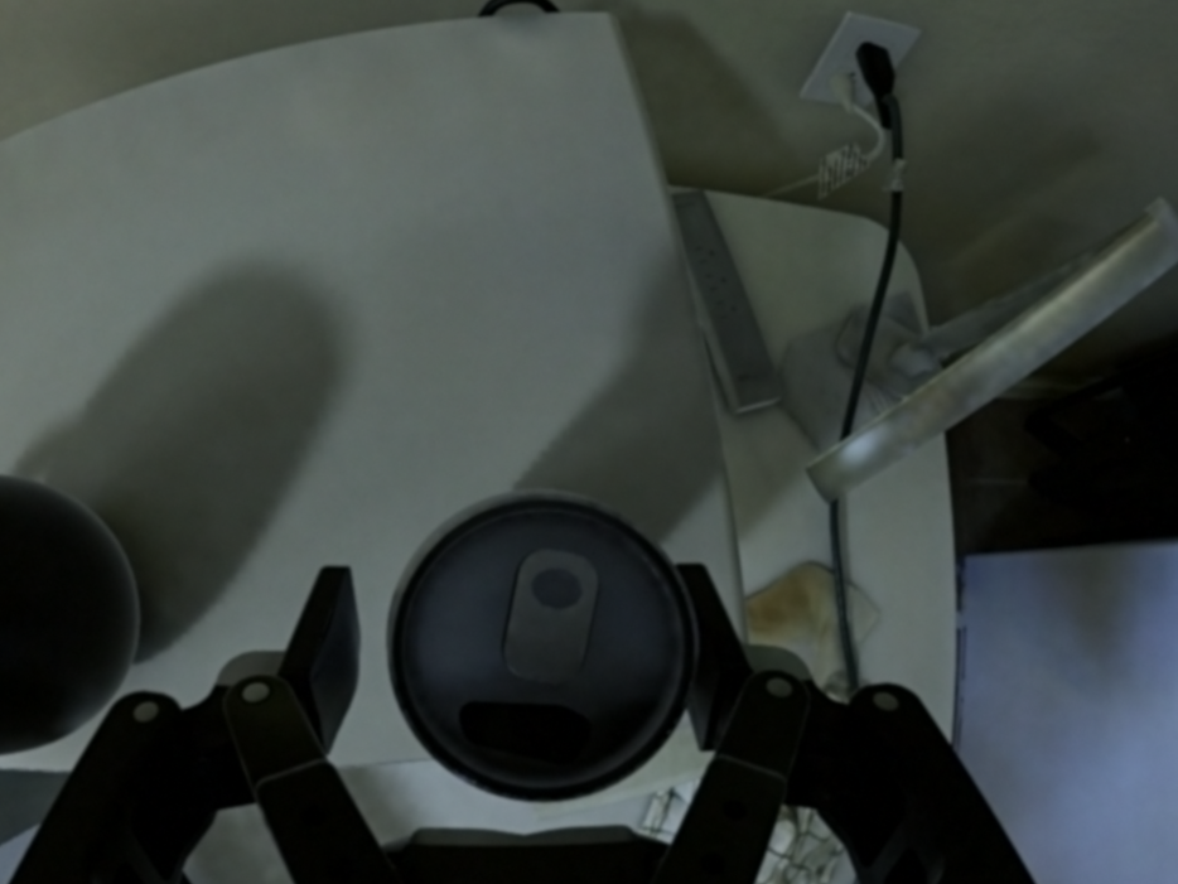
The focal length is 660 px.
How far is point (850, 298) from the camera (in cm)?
59.7
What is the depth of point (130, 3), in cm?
31.8
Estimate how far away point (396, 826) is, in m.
0.539
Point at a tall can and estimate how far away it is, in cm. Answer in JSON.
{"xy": [589, 689], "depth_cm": 11.3}
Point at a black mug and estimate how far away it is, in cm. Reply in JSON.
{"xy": [25, 637], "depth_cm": 15.9}
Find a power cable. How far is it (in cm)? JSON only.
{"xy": [868, 334], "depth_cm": 45.0}
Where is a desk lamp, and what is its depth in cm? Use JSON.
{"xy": [1080, 289], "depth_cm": 26.9}
